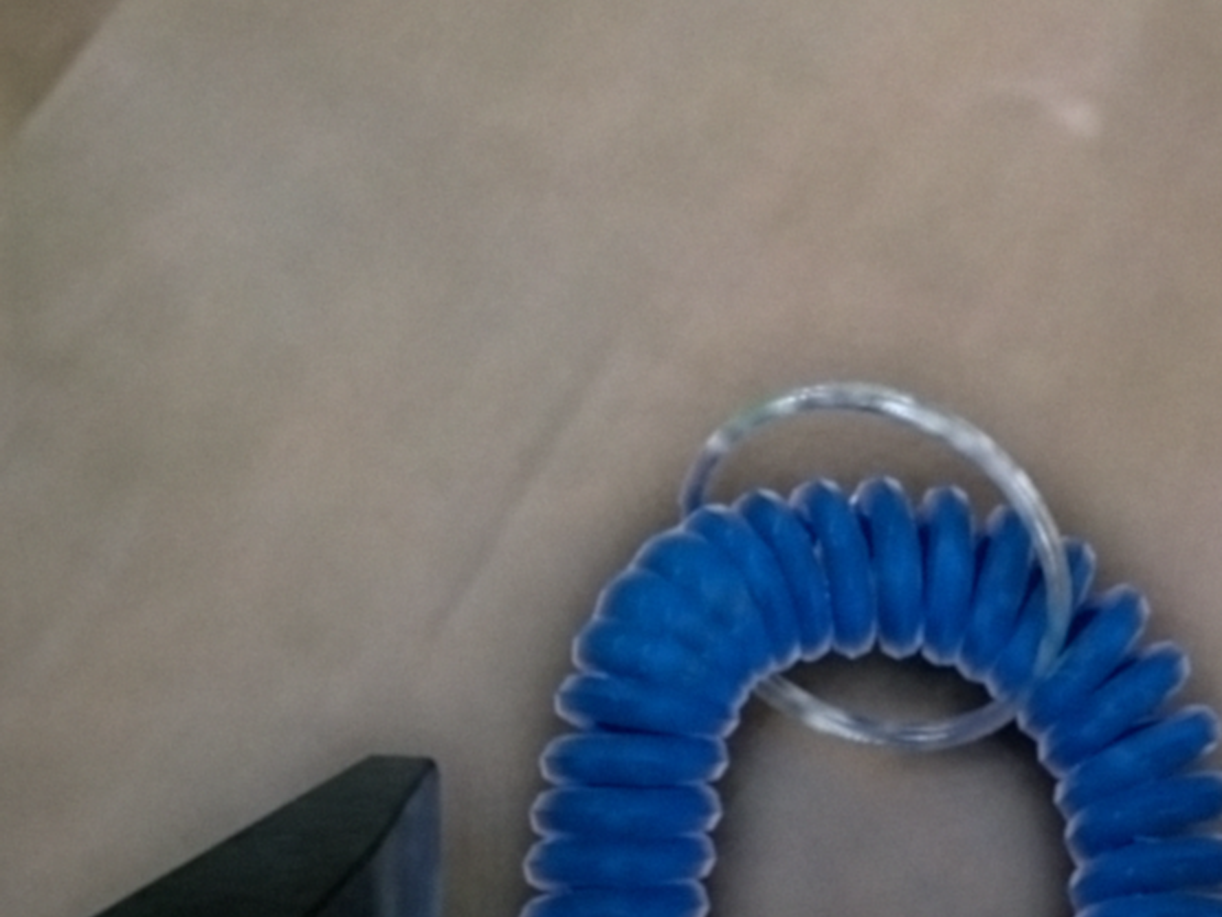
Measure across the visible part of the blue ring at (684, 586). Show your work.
Physical size ≈ 3.8 cm
Opposite edges: (558, 714), (1212, 714)
Size in pixels = 1212 − 558 = 654 px
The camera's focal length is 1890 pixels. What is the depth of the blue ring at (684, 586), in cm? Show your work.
Distance = focal length × physical size ÷ size in pixels = 1890 × 3.8 ÷ 654 = 11.0 cm
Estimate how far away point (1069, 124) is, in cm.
13.8
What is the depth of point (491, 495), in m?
0.125
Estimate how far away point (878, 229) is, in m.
0.134
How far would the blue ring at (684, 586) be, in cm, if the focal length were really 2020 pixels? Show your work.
Distance = focal length × physical size ÷ size in pixels = 2020 × 3.8 ÷ 654 = 11.7 cm
